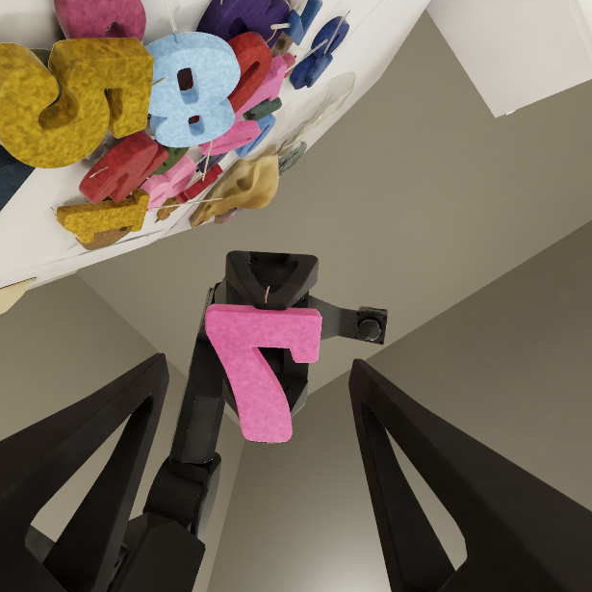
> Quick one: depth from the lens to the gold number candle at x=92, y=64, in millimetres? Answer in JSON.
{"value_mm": 96}
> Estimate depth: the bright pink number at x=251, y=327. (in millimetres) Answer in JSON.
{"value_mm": 134}
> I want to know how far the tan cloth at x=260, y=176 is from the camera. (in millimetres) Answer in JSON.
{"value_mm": 525}
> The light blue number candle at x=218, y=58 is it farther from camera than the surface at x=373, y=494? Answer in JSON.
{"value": true}
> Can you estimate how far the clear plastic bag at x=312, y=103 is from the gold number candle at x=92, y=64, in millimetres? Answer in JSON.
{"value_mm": 440}
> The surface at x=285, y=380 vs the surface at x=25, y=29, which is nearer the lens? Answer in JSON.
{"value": "surface at x=25, y=29"}
